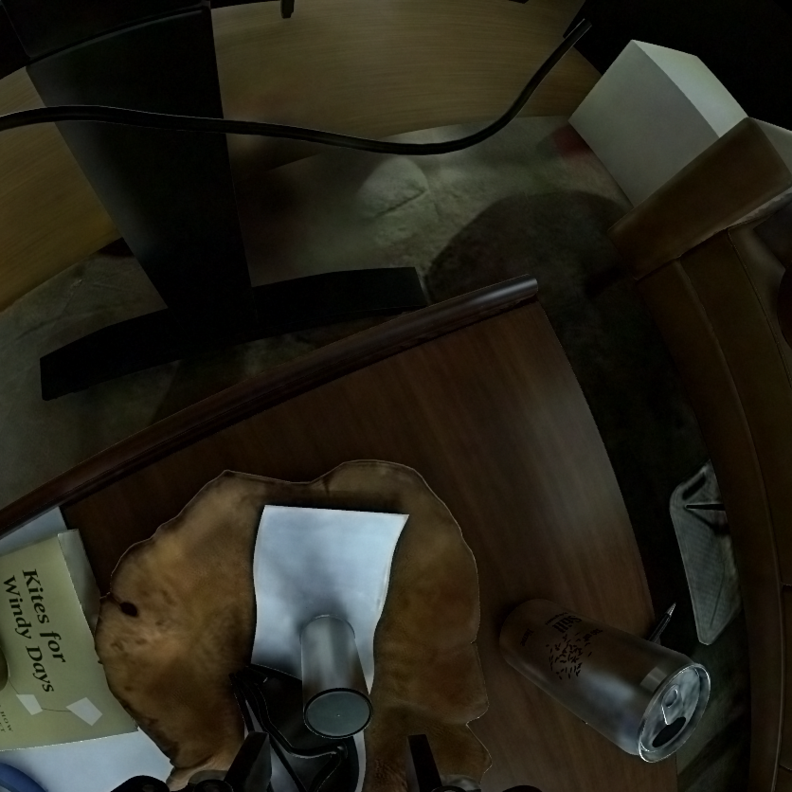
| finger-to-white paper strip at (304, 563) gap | 112 mm. |
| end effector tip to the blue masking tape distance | 329 mm. |
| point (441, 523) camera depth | 236 mm. |
